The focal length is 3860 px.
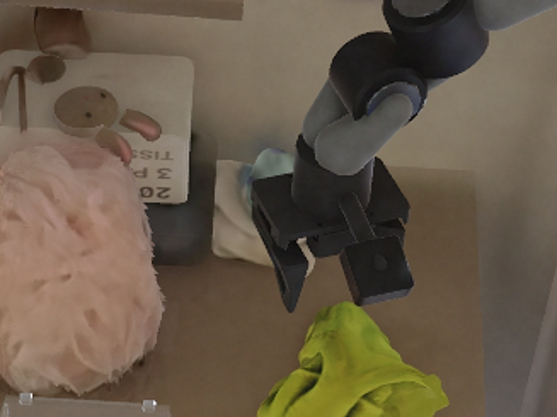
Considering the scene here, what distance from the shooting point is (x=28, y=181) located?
2.929 metres

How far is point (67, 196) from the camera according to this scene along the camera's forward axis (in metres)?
2.926

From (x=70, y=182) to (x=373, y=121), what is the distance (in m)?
0.316

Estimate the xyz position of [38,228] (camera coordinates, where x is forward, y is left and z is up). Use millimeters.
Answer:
(2907, 181, -15)

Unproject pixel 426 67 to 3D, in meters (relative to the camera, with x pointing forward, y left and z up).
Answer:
(2.712, -0.104, 0.099)

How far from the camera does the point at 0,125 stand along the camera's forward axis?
9.797 feet

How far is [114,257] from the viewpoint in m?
2.907

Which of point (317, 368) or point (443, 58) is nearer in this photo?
point (443, 58)

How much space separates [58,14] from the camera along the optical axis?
9.955 ft

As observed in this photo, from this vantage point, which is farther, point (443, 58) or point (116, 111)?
point (116, 111)

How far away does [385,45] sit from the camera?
272.3cm

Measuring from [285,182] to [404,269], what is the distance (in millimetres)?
129

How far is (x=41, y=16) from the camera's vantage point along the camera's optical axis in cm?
303.4

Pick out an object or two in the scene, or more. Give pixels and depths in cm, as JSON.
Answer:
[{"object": "brown bunny", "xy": [91, 114], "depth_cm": 298.2}, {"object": "green cloth", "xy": [348, 351], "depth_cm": 293.3}]

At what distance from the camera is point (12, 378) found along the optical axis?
9.459ft

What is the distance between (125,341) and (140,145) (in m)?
0.181

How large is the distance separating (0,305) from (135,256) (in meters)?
0.113
